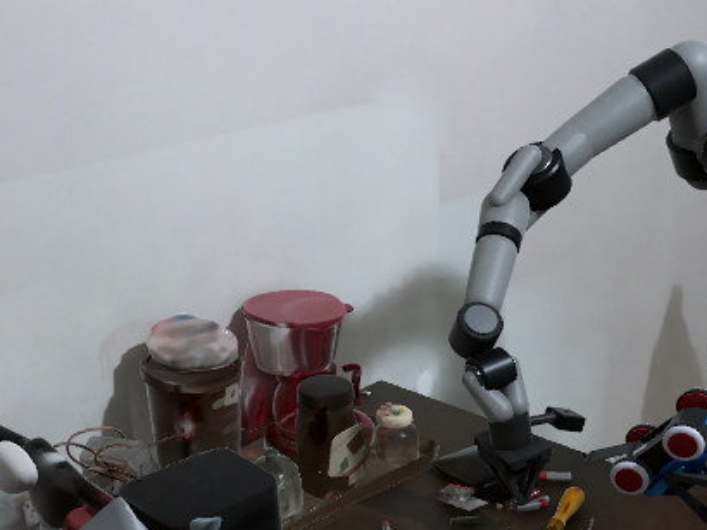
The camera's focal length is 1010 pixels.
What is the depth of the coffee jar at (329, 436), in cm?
156.6
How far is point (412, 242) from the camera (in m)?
2.001
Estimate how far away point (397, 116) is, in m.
1.877
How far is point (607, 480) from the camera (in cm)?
158.3
